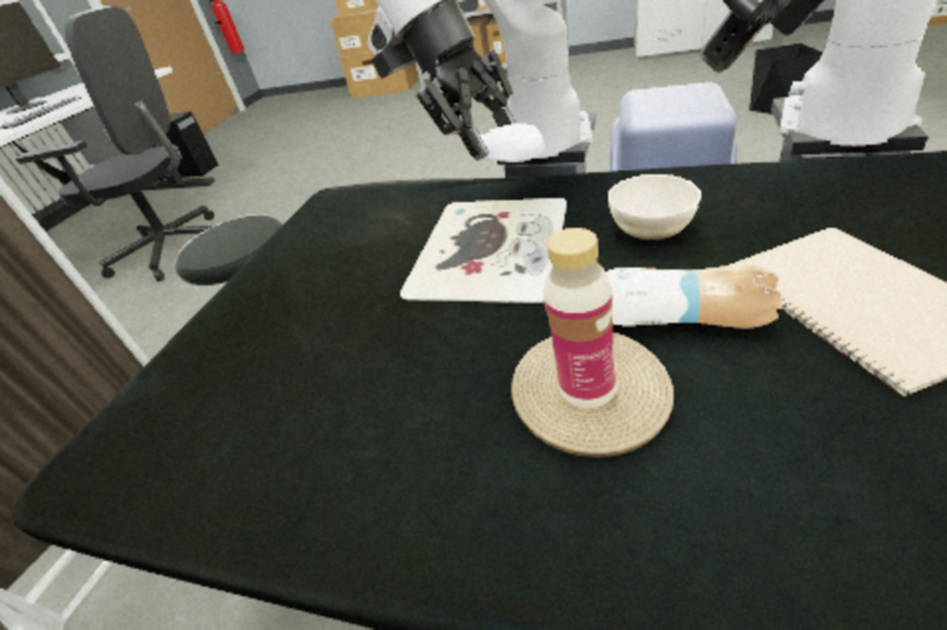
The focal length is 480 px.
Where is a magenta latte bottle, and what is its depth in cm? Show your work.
Position in the image: (589, 365)
Endpoints: (553, 336), (612, 333)
Apparent span = √((612 − 553)² + (336 − 333)²) = 59 px
Real span ≈ 5.0 cm
Depth = focal length × real span / apparent span = 480 × 5.0 / 59 = 40.7 cm
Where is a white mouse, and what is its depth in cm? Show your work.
Position in the image: (510, 141)
Endpoints: (485, 143), (544, 143)
Apparent span = 544 − 485 = 59 px
Real span ≈ 7.0 cm
Depth = focal length × real span / apparent span = 480 × 7.0 / 59 = 56.9 cm
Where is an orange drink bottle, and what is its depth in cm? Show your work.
Position in the image: (755, 284)
Endpoints: (694, 269), (694, 322)
Apparent span = 322 − 269 = 53 px
Real span ≈ 5.6 cm
Depth = focal length × real span / apparent span = 480 × 5.6 / 53 = 50.7 cm
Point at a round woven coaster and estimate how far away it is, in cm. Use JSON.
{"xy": [567, 430], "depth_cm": 45.0}
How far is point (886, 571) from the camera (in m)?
0.33
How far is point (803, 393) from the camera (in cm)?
44.7
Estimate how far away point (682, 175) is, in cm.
80.2
